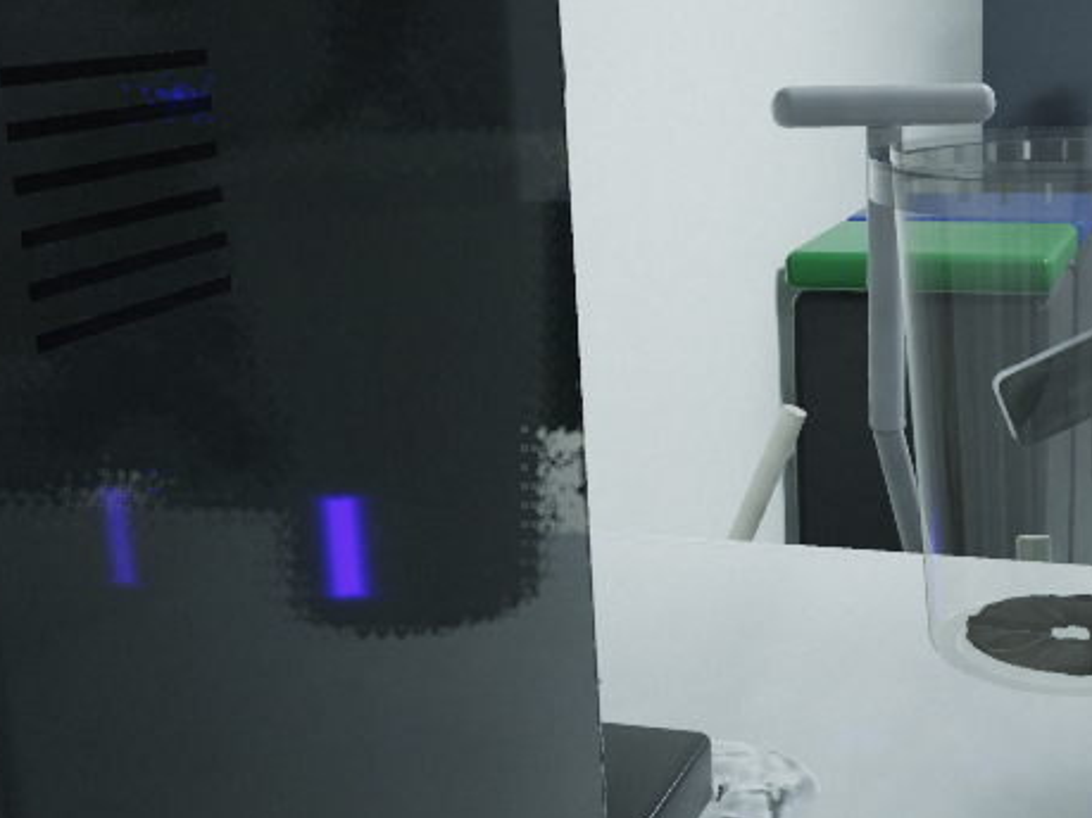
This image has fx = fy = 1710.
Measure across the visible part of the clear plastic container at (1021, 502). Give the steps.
True span ≈ 15.5 cm
Edge pixels: (1084, 126), (1084, 696)
Apparent span = 696 − 126 = 570 px
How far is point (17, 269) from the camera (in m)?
0.20
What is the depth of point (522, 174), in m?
0.34
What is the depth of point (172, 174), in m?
0.23
